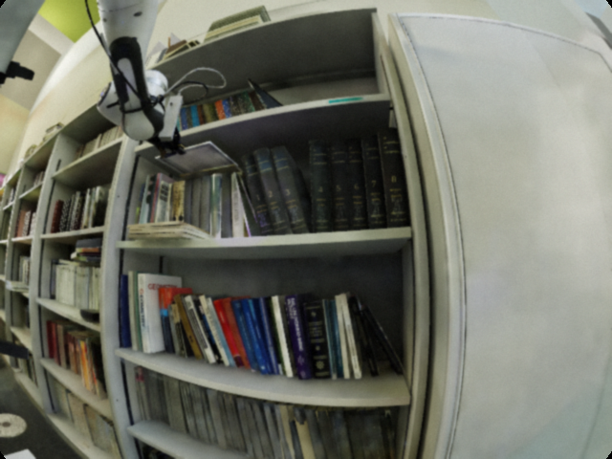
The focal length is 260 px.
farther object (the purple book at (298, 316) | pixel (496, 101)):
purple book at (298, 316)
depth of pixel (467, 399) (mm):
336
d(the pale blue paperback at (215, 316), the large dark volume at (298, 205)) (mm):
442
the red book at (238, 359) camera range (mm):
723
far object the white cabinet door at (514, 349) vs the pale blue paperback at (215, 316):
pale blue paperback
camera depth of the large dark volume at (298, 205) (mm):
693
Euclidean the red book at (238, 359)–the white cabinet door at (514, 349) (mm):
732
